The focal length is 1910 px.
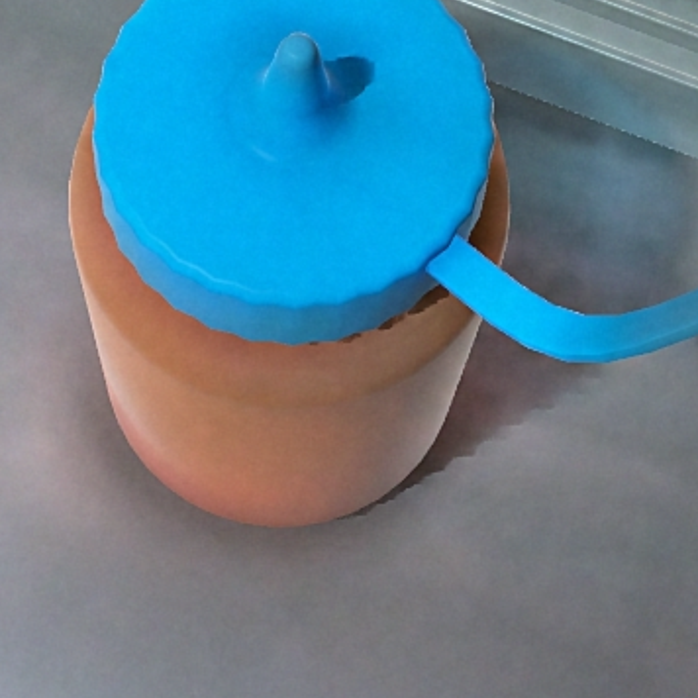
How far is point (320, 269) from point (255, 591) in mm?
127

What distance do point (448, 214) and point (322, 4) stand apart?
0.038m

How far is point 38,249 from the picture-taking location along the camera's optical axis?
40.1 cm

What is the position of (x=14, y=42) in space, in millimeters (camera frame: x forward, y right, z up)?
(416, -73, 67)

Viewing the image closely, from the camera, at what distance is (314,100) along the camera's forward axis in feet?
0.874

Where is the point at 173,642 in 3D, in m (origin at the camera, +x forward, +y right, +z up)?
(0.378, -0.035, -0.058)

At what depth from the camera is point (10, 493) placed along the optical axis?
38.5 cm

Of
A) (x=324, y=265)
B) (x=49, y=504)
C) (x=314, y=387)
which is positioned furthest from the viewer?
(x=49, y=504)

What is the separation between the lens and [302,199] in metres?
0.273

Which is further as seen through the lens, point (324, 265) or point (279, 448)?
point (279, 448)

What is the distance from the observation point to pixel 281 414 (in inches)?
11.85

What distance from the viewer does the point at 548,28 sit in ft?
1.263

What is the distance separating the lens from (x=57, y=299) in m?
0.398

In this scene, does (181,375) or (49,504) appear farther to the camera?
(49,504)

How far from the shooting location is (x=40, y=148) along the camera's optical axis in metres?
0.408

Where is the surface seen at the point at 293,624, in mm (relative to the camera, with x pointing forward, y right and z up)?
(380, -11, -54)

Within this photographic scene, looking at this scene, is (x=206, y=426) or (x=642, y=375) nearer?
(x=206, y=426)

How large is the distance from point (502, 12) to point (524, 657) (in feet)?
0.424

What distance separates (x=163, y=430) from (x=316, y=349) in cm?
5.6

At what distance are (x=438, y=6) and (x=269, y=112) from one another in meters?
0.034

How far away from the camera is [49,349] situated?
1.296 ft

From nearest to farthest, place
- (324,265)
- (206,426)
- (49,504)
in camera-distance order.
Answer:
(324,265)
(206,426)
(49,504)

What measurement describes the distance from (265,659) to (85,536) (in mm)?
44
